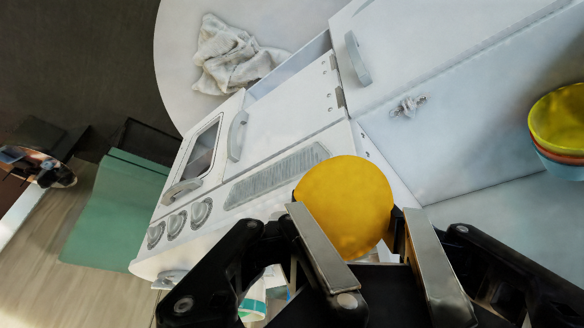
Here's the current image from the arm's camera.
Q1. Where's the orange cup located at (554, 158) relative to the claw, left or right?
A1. Right.

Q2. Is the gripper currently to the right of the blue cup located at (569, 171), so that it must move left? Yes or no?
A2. No.

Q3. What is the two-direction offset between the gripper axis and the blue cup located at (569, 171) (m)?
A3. 0.287 m to the right, then 0.014 m down.

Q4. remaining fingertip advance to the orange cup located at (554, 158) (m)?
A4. 0.112 m.

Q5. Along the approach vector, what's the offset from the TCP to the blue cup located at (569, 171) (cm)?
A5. 11.8 cm.

